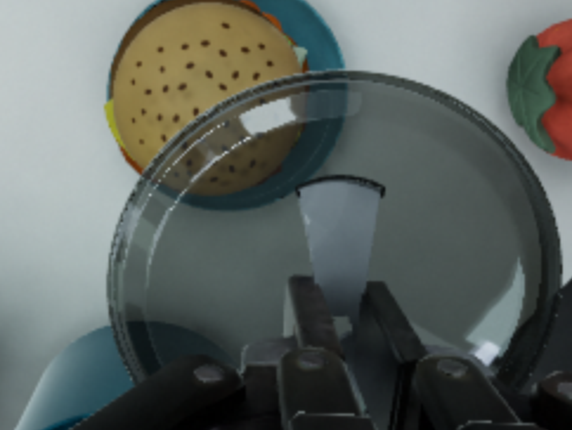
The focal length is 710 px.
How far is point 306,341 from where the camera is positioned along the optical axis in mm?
140

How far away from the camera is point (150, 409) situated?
0.108m

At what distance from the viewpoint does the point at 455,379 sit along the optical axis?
0.126 metres

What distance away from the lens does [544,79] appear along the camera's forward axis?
273 millimetres

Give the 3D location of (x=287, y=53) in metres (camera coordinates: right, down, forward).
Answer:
(0.000, -0.053, 0.235)

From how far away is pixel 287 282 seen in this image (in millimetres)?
168

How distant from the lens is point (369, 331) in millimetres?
157

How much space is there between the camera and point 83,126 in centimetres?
29.1

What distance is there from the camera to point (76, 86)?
0.936 ft

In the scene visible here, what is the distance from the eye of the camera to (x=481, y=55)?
30.2 cm
